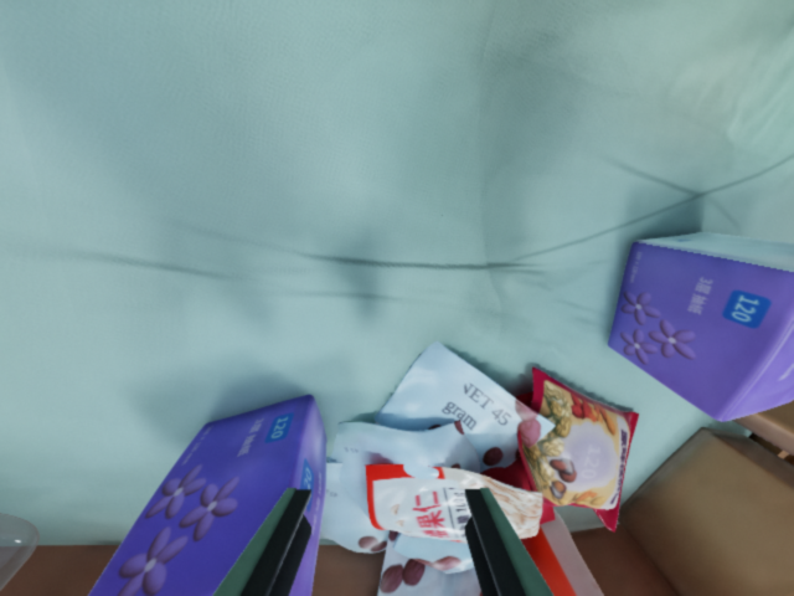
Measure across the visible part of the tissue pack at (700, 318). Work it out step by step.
Physical size ≈ 14.8 cm
Edges: (700, 232), (700, 409)
Size in the image = 409 - 232 = 177 px
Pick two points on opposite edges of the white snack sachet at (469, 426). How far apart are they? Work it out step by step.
Physical size ≈ 14.9 cm
Edges: (402, 378), (515, 459)
Size in the image = sqrt((515 - 402)^2 + (459 - 378)^2) = 139 px
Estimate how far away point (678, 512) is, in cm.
36.6
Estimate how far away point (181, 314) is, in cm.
18.9
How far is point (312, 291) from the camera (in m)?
0.198
